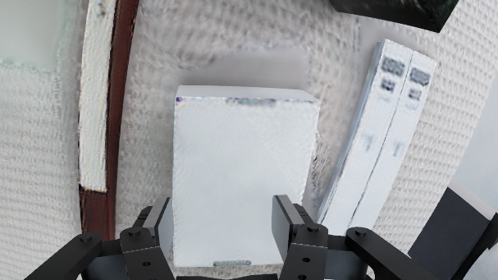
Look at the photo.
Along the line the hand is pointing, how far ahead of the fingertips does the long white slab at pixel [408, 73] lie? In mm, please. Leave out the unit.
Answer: 70
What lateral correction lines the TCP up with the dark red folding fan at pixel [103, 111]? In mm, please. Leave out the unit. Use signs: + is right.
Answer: -80
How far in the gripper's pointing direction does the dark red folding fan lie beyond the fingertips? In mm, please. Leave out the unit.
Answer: 56
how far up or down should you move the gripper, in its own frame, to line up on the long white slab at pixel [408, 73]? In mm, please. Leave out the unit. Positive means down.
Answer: -82
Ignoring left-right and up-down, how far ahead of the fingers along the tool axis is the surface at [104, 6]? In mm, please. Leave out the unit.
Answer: 40
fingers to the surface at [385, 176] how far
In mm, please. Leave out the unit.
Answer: 167
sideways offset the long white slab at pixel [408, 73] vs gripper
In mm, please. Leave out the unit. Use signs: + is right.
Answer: +150
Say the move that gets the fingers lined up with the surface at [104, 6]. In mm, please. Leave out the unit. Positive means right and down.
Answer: [-72, -118]
